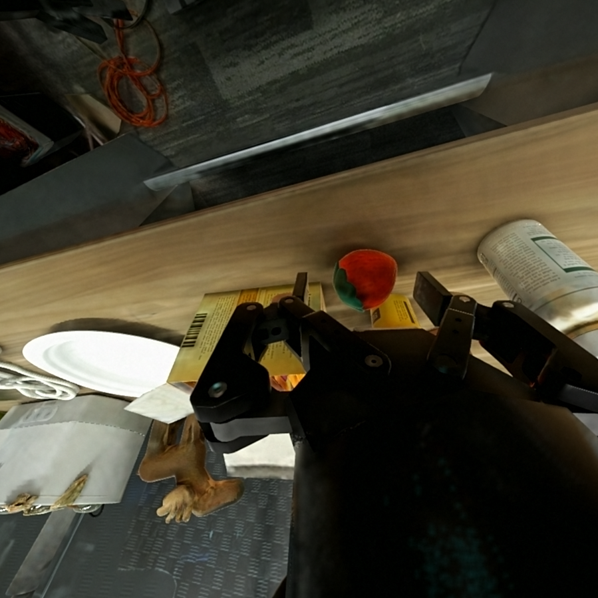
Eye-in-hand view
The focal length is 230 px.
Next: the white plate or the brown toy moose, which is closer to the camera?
the white plate
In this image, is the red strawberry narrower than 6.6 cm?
yes
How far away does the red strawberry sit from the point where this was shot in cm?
14.7 cm
